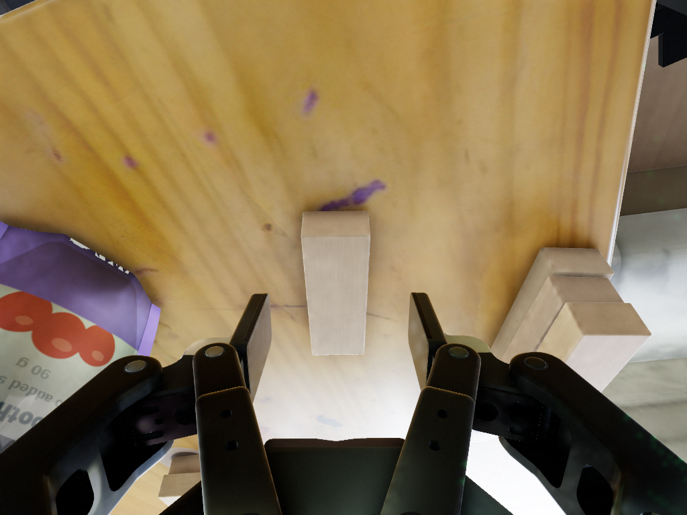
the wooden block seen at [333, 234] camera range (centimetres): 15
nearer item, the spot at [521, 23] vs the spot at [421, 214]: spot at [521, 23]
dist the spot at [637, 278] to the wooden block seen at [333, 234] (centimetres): 117
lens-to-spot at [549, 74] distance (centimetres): 13
